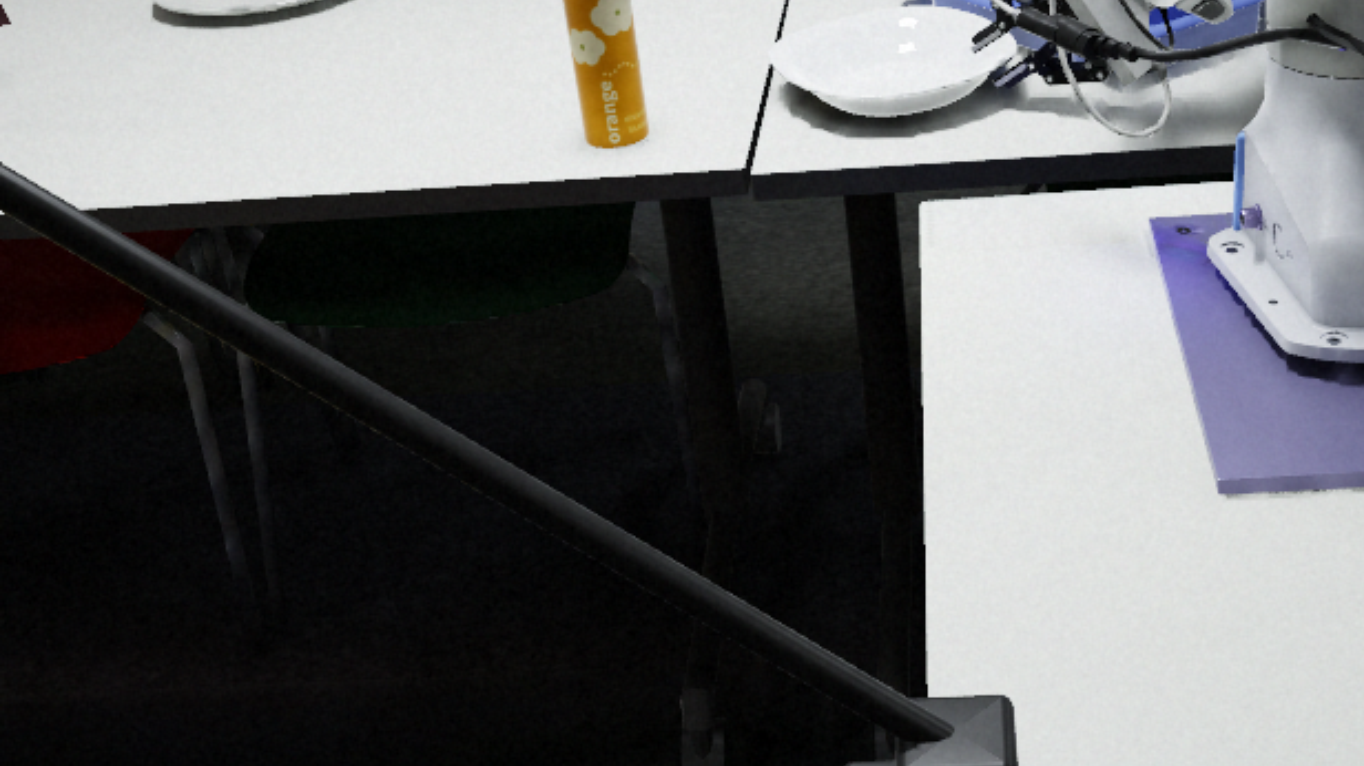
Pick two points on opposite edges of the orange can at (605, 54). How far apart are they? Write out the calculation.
True span ≈ 5.6 cm
Edges: (571, 59), (637, 50)
Span in pixels = √((637 − 571)² + (59 − 50)²) = 67 px
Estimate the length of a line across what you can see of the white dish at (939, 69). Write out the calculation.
True span ≈ 21.6 cm
Edges: (770, 60), (1009, 60)
Span in pixels = 1009 − 770 = 239 px
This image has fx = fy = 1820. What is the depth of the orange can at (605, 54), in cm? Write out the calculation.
Distance from the camera = focal length × true span / span in pixels = 1820 × 5.6 / 67 = 152.1 cm
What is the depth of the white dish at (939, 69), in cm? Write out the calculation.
Distance from the camera = focal length × true span / span in pixels = 1820 × 21.6 / 239 = 164.5 cm
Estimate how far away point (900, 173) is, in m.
1.504
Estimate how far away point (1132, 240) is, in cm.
129.2
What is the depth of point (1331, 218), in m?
1.087
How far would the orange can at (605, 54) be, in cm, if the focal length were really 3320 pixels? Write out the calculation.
Distance from the camera = focal length × true span / span in pixels = 3320 × 5.6 / 67 = 277.5 cm
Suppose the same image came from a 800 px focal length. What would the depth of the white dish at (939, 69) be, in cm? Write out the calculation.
Distance from the camera = focal length × true span / span in pixels = 800 × 21.6 / 239 = 72.3 cm
